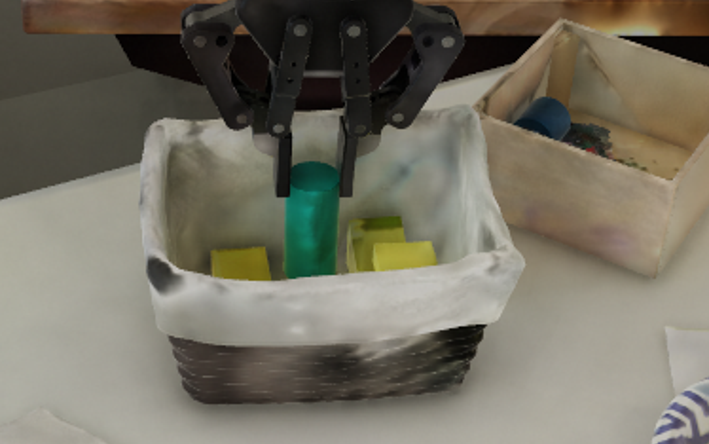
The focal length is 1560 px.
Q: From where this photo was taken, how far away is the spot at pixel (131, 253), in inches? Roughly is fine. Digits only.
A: 35
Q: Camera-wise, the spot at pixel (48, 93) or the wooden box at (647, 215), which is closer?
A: wooden box at (647, 215)
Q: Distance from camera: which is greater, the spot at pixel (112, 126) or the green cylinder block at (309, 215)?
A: spot at pixel (112, 126)
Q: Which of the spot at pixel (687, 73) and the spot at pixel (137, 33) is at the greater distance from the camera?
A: spot at pixel (137, 33)
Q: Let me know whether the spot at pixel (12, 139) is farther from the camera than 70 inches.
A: yes
